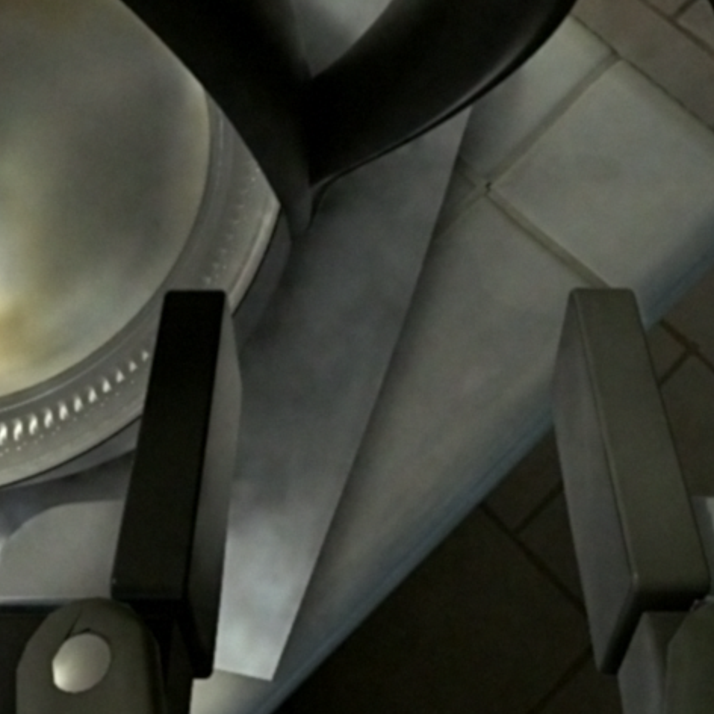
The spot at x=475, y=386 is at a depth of 24.2cm.
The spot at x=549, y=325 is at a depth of 24.2cm.
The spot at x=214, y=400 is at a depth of 10.4cm.
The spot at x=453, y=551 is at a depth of 115.3cm.
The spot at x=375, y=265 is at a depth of 24.8cm.
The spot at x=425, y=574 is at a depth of 115.2cm.
